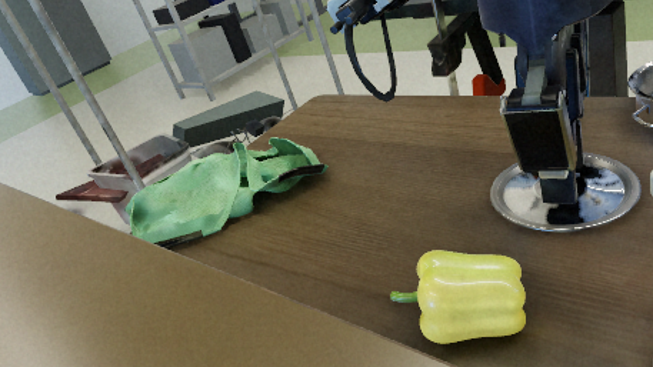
Operator: Is the yellow bell pepper at (465, 312) at less than 40 cm from the camera? True or false?
Robot: true
Operator: How far back from the lens is the green cloth at (177, 203)? Roughly is fine.
Robot: 48 cm
Operator: Between pixel (147, 267) and pixel (606, 293), what's closest to the camera?
Robot: pixel (147, 267)
Operator: For this image, determine the depth of pixel (313, 269). Roughly is fine.
Robot: 38 cm
Operator: What distance is pixel (255, 329) from the camera at? Roughly is fine.
Robot: 16 cm
Operator: Looking at this photo, is pixel (415, 263) farther from the camera than pixel (529, 97)? True or false?
Robot: true
